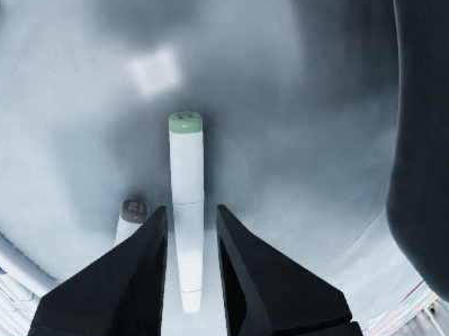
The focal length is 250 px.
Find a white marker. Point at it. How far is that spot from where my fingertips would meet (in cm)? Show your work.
Where the fingertips would meet: at (191, 215), depth ≈ 11.6 cm
White marker: at (182, 141), depth ≈ 9.4 cm
Forward = object depth - fingertip depth = 9.4 - 11.6 = -2.2 cm
Right of the fingertips ≈ -0.4 cm
Down from the fingertips ≈ -3.3 cm
Distance = √(forward² + right² + down²) = √((-2.2)² + (-0.4)² + (-3.3)²) = 4.0 cm
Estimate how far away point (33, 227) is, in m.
0.122
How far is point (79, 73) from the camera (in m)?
0.087
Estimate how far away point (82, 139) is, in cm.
10.2
